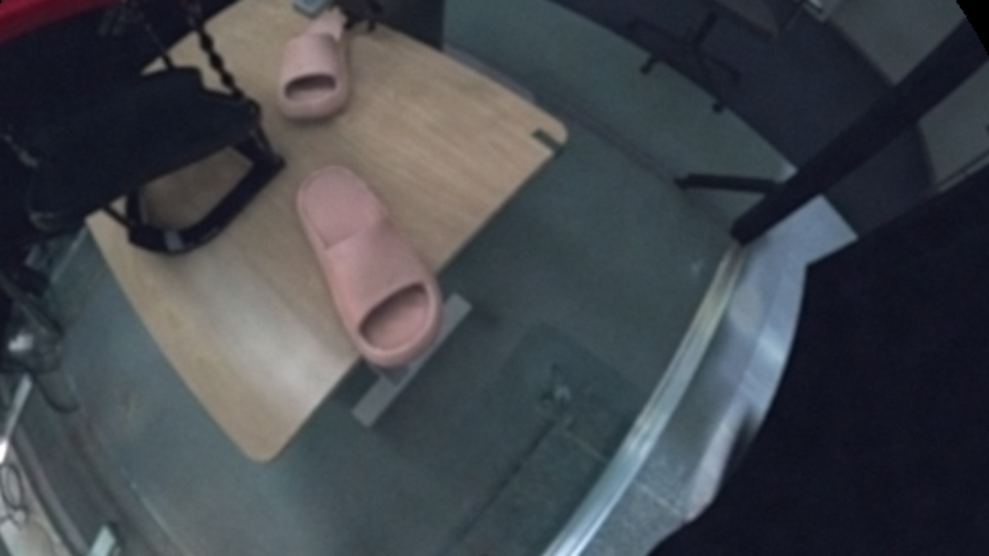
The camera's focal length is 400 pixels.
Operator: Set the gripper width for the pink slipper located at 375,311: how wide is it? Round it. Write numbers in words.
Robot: four inches
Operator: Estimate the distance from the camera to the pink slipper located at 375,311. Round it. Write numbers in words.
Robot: sixteen inches
